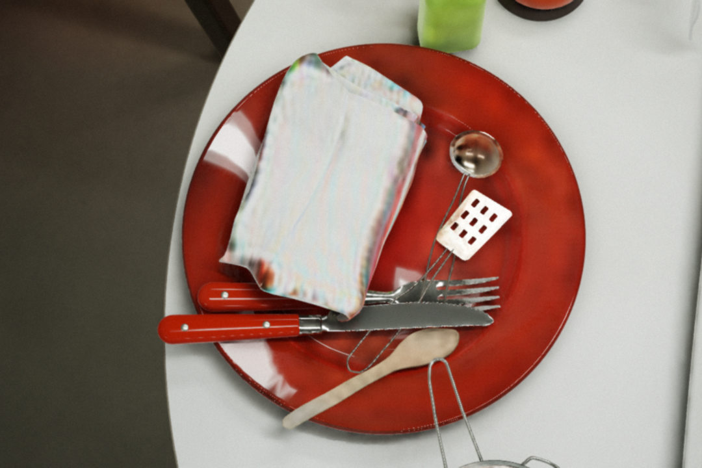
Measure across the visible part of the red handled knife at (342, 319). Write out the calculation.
Actual size ≈ 20.7 cm
Edge pixels: (157, 330), (486, 312)
Apparent size = sqrt((486 - 157)^2 + (330 - 312)^2) = 329 px
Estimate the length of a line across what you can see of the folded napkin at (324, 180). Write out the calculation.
Actual size ≈ 9.7 cm
Edge pixels: (257, 154), (399, 210)
Apparent size = sqrt((399 - 257)^2 + (210 - 154)^2) = 153 px
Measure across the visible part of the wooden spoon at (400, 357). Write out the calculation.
Actual size ≈ 10.7 cm
Edge pixels: (308, 401), (457, 331)
Apparent size = sqrt((457 - 308)^2 + (401 - 331)^2) = 165 px
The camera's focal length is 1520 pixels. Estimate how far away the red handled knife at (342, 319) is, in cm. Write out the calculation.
Distance from the camera = focal length * actual size / apparent size = 1520 * 20.7 / 329 = 95.6 cm
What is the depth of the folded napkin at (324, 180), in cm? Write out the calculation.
Distance from the camera = focal length * actual size / apparent size = 1520 * 9.7 / 153 = 96.4 cm
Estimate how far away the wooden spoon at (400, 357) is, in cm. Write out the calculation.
Distance from the camera = focal length * actual size / apparent size = 1520 * 10.7 / 165 = 98.6 cm
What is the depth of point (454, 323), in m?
0.967
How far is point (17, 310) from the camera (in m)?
1.719
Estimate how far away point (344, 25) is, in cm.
103.2
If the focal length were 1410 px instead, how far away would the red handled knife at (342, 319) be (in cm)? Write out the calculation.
Distance from the camera = focal length * actual size / apparent size = 1410 * 20.7 / 329 = 88.7 cm
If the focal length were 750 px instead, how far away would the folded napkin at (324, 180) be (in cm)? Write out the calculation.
Distance from the camera = focal length * actual size / apparent size = 750 * 9.7 / 153 = 47.5 cm
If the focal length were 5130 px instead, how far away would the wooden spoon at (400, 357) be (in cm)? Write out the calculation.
Distance from the camera = focal length * actual size / apparent size = 5130 * 10.7 / 165 = 332.7 cm
